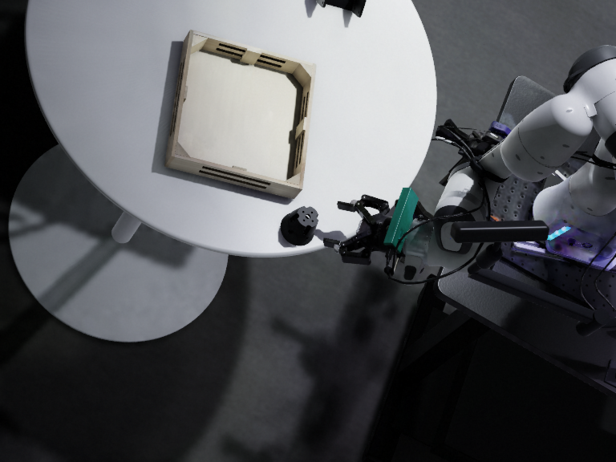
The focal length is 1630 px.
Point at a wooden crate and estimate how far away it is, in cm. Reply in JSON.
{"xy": [257, 139], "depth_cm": 340.0}
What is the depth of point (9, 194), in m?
4.330
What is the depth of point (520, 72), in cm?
506.9
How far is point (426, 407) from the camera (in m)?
4.385
